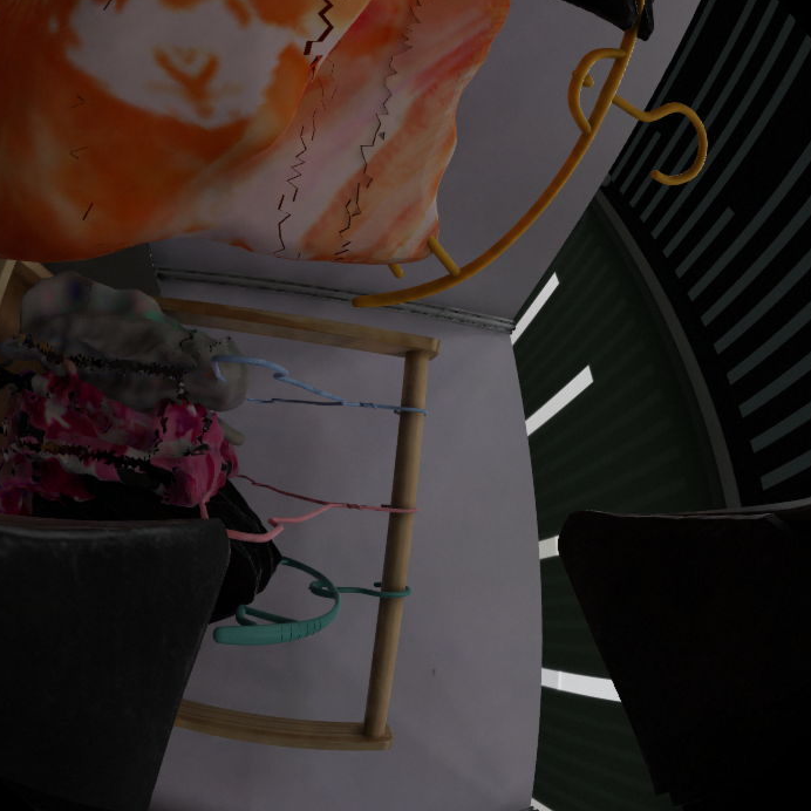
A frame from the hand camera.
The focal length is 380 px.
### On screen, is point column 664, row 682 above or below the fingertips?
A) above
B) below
B

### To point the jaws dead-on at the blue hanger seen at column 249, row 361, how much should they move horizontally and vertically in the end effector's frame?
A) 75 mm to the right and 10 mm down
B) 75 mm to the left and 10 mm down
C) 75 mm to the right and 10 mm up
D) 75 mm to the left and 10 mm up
B

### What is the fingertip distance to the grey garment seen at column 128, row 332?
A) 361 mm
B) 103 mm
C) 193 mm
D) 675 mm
A

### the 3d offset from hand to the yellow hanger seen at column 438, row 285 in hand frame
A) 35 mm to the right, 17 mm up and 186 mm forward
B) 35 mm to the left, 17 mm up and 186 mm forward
A

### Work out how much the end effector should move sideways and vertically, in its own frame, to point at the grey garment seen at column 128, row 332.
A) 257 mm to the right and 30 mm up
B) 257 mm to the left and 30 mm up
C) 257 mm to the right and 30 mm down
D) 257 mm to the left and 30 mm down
D

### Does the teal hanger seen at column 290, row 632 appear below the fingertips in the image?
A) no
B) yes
B

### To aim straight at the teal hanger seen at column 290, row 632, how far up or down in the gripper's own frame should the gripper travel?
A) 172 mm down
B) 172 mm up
A

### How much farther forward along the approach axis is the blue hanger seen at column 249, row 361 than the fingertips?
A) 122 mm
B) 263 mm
A

